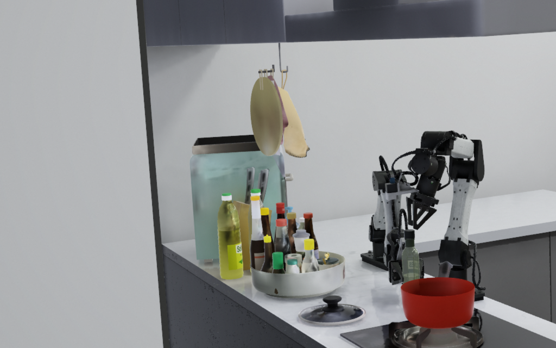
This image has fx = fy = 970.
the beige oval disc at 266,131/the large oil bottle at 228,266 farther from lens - the large oil bottle
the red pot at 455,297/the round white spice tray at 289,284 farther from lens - the round white spice tray
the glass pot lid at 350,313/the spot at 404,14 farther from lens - the glass pot lid at 350,313
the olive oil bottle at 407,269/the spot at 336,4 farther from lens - the olive oil bottle at 407,269
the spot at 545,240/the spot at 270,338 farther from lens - the spot at 545,240
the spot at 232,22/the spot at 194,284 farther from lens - the spot at 194,284
